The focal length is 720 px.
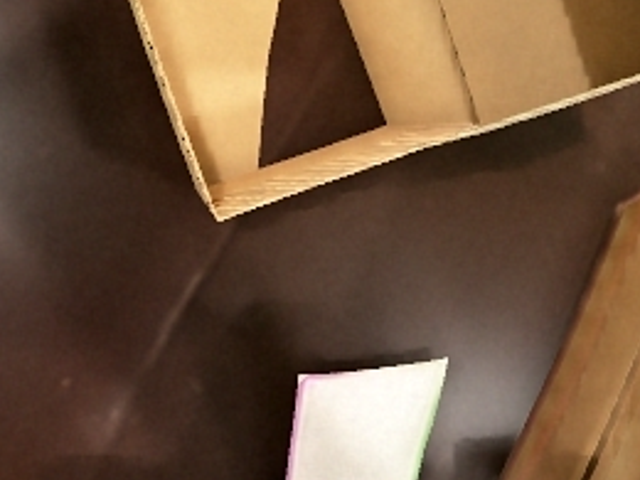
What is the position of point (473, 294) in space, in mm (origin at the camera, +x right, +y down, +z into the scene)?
(53, 19, 246)

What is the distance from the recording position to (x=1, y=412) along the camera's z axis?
7.84 inches

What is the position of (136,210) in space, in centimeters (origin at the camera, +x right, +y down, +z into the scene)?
(-5.5, -0.8, 21.0)

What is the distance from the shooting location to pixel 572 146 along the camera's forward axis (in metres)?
0.26

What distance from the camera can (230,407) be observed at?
221 millimetres

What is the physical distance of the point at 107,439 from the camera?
0.687ft

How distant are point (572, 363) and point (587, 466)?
0.04 m

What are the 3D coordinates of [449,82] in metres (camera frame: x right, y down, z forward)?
(0.037, -0.045, 0.199)

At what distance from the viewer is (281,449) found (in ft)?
0.74

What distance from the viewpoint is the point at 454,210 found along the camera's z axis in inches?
9.53

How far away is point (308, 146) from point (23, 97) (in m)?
0.09

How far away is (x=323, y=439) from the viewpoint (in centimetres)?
19.5

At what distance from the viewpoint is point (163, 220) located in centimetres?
21.2

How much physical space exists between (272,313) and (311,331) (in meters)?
0.01

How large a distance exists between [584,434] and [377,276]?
0.279 feet

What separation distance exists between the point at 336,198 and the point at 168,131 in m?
0.06

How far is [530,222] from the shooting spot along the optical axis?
0.827 feet
